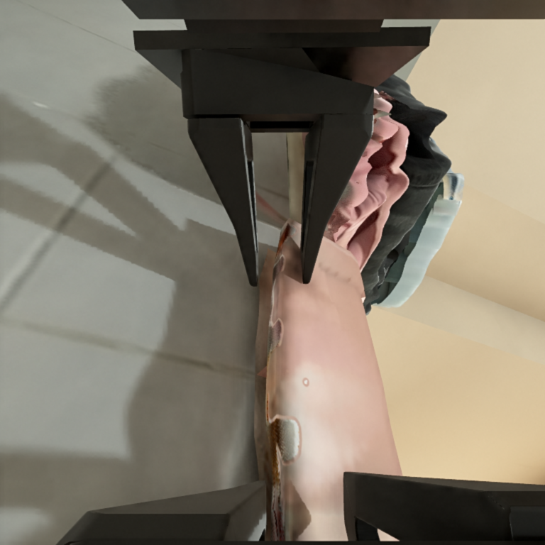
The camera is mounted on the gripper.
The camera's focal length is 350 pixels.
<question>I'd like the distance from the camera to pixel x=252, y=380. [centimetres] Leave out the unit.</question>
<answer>15.6</answer>
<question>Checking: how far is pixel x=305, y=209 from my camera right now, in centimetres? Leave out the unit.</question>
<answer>18.1</answer>
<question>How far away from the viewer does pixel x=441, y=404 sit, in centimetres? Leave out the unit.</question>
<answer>109.5</answer>
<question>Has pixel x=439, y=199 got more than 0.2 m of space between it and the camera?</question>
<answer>Yes.</answer>
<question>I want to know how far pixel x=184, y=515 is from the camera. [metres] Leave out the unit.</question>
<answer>0.041</answer>
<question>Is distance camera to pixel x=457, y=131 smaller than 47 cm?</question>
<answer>No.</answer>
